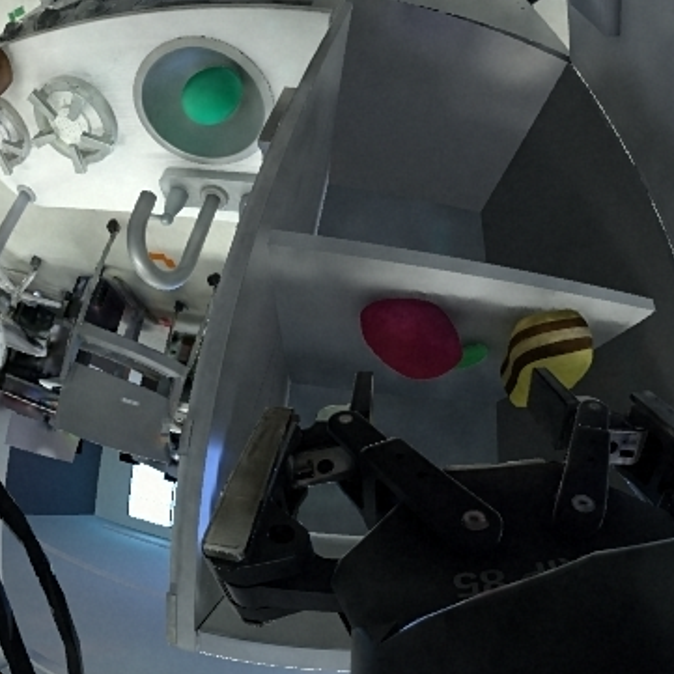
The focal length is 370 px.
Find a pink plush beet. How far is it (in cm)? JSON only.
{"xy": [398, 327], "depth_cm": 17.7}
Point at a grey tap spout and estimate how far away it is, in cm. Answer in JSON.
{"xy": [135, 224], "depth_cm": 27.9}
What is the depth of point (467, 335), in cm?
24.7
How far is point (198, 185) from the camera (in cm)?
39.1
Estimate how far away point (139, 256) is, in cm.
28.4
